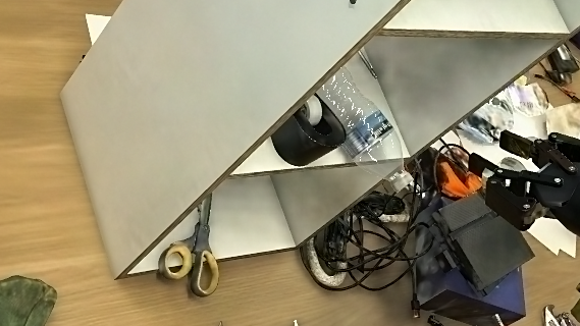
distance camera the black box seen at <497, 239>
1.56 m
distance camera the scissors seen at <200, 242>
1.37 m
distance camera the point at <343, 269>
1.48 m
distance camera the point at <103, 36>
1.28 m
